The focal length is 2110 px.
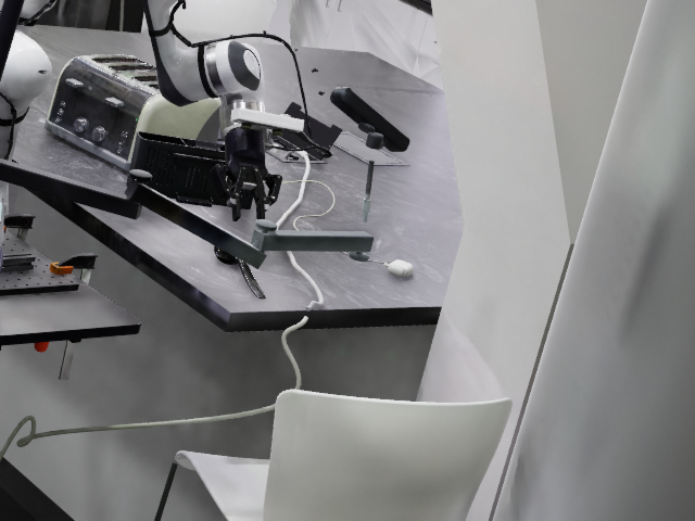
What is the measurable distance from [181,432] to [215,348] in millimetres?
225

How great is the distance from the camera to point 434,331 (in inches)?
159.01

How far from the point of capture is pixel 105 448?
487.1 cm

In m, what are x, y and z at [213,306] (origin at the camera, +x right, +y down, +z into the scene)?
(-0.235, 0.081, 3.695)

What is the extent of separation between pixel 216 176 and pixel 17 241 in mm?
425

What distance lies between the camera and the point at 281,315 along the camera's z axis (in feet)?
12.253

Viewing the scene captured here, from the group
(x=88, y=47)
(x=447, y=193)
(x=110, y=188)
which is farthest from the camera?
(x=88, y=47)

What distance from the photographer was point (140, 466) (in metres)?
4.768

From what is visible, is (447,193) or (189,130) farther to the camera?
(447,193)

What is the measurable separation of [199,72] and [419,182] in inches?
41.39

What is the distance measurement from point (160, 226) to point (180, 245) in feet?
0.331

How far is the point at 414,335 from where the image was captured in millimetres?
4082

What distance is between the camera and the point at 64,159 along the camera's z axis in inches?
168.77

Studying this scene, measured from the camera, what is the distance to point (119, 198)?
334.9 cm

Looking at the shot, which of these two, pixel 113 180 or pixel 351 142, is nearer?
pixel 113 180

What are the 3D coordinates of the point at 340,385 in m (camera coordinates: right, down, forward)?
(-0.014, 0.252, 4.248)

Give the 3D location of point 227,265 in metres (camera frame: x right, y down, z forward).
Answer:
(-0.222, 0.009, 3.899)

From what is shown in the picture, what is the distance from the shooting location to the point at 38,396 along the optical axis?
5.082 m

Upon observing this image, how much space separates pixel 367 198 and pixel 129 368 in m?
1.342

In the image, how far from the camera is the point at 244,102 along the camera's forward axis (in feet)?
12.885

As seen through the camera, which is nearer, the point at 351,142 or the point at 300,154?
the point at 300,154

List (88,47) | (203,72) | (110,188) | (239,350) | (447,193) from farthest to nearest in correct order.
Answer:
(88,47)
(447,193)
(239,350)
(110,188)
(203,72)

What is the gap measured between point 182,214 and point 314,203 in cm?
106.6
